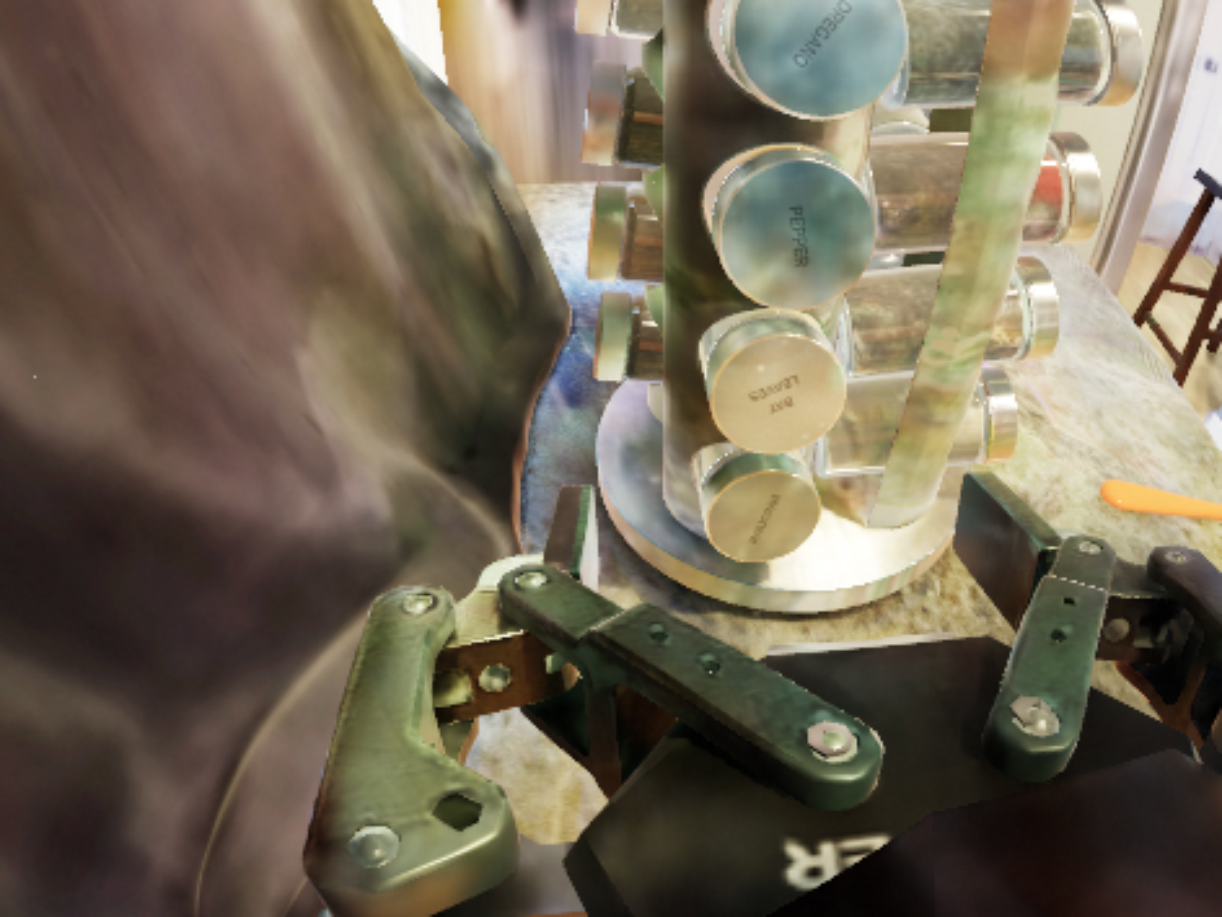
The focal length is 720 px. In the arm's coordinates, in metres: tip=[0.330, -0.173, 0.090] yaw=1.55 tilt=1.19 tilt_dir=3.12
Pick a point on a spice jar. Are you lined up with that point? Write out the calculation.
Spice jar: at (819, 247)
Spot straight below the gripper: (732, 736)
Offset right in the image ≈ 0.019 m
Offset up in the image ≈ 0.053 m
Image right, in the arm's axes = (cos(yaw), sin(yaw)) = (cos(1.55), sin(1.55)) = (0.021, 1.000)
Image up, in the arm's axes = (-sin(yaw), cos(yaw)) = (-1.000, 0.021)
Move = offset right * image right + offset up * image up = 0.019 * (0.021, 1.000) + 0.053 * (-1.000, 0.021) = (-0.053, 0.020) m
Goal = tip + move = (0.330, -0.173) + (-0.053, 0.020) = (0.277, -0.153) m
Length of the move = sqrt((-0.053)^2 + 0.020^2) = 0.057 m
Lined up (within 0.02 m)? 0.057 >= 0.02, so no
